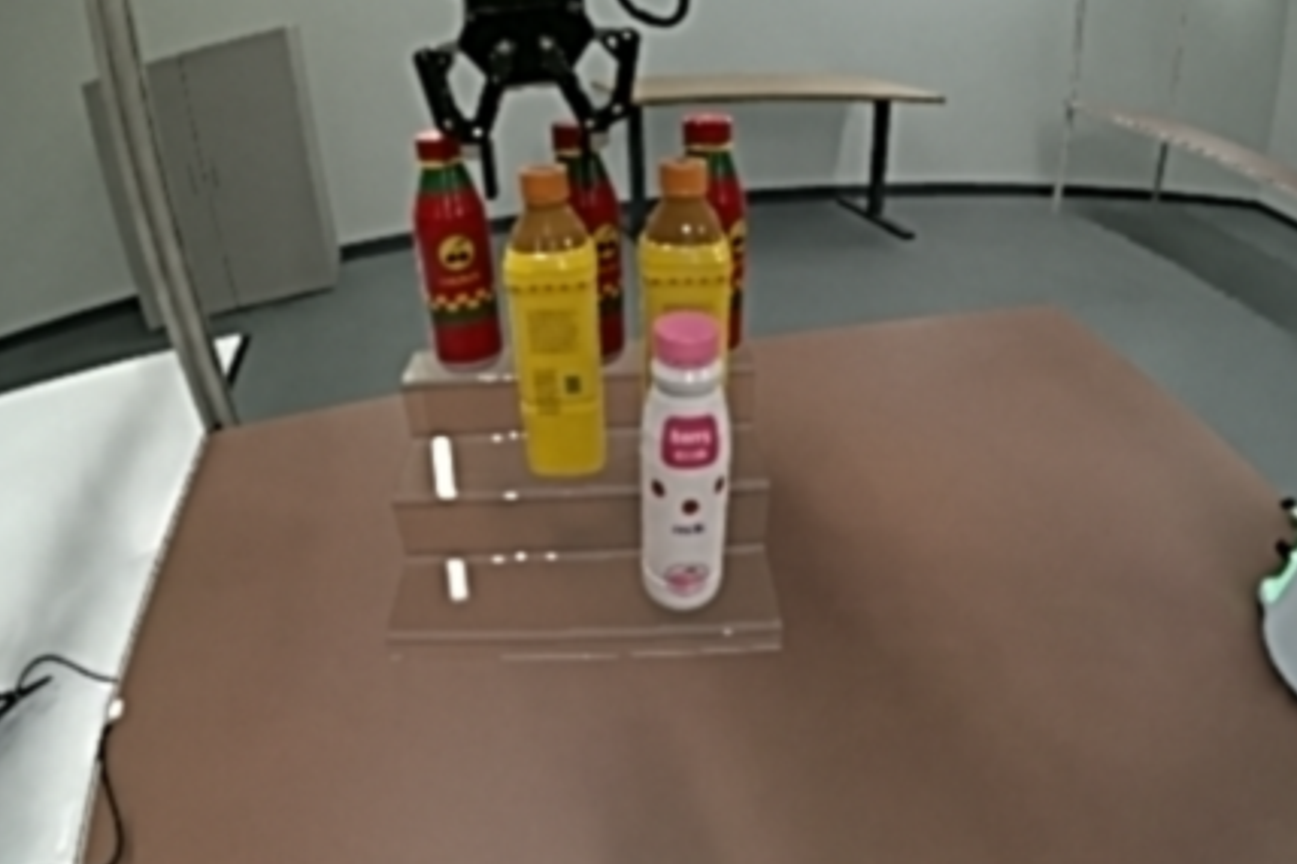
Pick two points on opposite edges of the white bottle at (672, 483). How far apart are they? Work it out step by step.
Real size ≈ 5.3 cm
Edges: (643, 483), (727, 483)
Apparent size = 727 - 643 = 84 px
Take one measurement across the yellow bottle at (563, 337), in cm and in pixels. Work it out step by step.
Real size ≈ 5.9 cm
Edges: (512, 340), (599, 336)
Apparent size = sqrt((599 - 512)^2 + (340 - 336)^2) = 87 px
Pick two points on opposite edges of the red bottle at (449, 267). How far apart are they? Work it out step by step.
Real size ≈ 5.5 cm
Edges: (421, 271), (493, 261)
Apparent size = sqrt((493 - 421)^2 + (271 - 261)^2) = 73 px
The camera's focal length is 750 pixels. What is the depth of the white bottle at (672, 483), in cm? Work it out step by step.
Depth = focal length * real size / apparent size = 750 * 5.3 / 84 = 47.3 cm
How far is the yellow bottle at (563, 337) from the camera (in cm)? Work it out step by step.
Depth = focal length * real size / apparent size = 750 * 5.9 / 87 = 50.9 cm
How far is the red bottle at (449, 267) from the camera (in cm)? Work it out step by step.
Depth = focal length * real size / apparent size = 750 * 5.5 / 73 = 56.5 cm
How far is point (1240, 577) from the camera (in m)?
0.508
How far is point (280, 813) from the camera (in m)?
0.429
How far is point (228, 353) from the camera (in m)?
1.006
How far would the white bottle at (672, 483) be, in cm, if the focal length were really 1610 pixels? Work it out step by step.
Depth = focal length * real size / apparent size = 1610 * 5.3 / 84 = 101.6 cm
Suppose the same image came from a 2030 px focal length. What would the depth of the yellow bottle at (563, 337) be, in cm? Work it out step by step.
Depth = focal length * real size / apparent size = 2030 * 5.9 / 87 = 137.7 cm
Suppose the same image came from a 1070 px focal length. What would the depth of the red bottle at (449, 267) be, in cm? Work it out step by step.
Depth = focal length * real size / apparent size = 1070 * 5.5 / 73 = 80.6 cm
